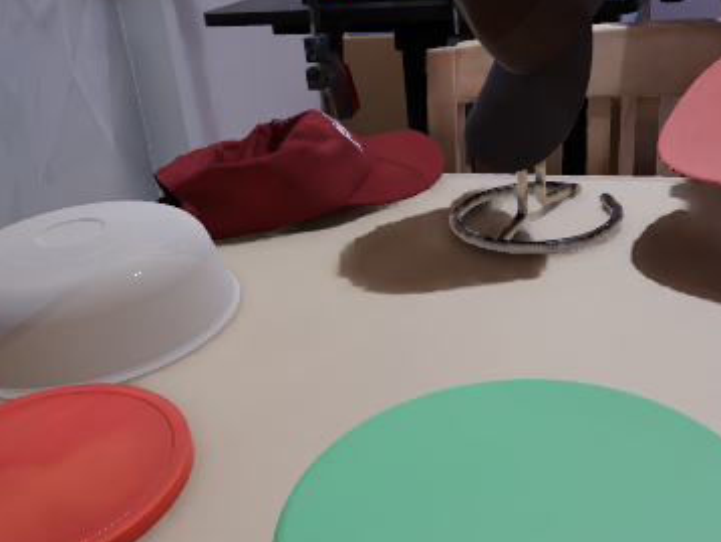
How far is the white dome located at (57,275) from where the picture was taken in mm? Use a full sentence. From the lens, the white dome located at (57,275) is about 505 mm away.
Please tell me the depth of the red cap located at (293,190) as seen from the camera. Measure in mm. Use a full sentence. Relative to the camera, the red cap located at (293,190) sits at a depth of 672 mm.
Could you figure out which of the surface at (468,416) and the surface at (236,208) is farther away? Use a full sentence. Looking at the surface at (468,416) and the surface at (236,208), the one further back is the surface at (236,208).
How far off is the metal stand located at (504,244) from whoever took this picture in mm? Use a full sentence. The camera sees the metal stand located at (504,244) at a depth of 602 mm.
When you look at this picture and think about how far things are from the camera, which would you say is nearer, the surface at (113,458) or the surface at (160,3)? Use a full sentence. Between the surface at (113,458) and the surface at (160,3), the one that comes first in depth is the surface at (113,458).
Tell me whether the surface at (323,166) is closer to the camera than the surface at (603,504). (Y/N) N
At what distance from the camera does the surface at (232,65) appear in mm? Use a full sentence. The depth of the surface at (232,65) is 2321 mm.
